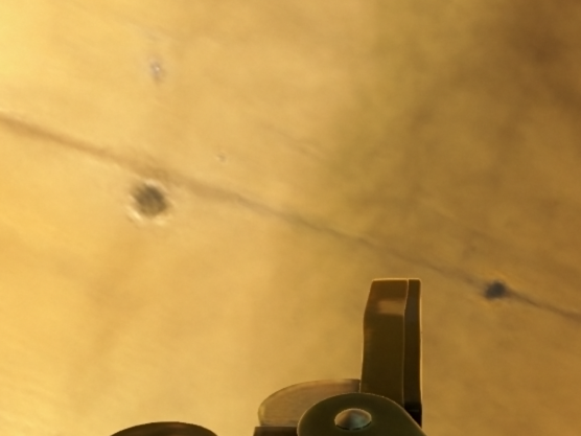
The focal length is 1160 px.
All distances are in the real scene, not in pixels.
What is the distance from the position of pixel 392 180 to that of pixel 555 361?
6.3 cm

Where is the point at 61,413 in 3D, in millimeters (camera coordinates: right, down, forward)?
(-61, 52, 313)

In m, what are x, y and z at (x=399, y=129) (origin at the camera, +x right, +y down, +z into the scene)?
(0.027, -0.022, 0.287)

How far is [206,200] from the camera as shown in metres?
0.297

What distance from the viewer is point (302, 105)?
0.289 metres

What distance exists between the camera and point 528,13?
27.7cm

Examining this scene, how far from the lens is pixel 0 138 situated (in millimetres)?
300

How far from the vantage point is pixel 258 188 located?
0.966 ft

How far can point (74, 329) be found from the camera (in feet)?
1.011

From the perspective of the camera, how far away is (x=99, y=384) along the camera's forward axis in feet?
1.018

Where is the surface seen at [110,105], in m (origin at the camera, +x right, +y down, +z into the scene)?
(-0.045, -0.028, 0.295)

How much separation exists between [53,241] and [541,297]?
126mm

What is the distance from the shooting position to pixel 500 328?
0.963 ft

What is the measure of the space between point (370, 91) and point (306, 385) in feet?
0.513

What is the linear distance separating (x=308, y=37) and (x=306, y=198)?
4.0 cm

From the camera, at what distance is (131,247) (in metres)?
0.302

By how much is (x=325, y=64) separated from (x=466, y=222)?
5.3 cm
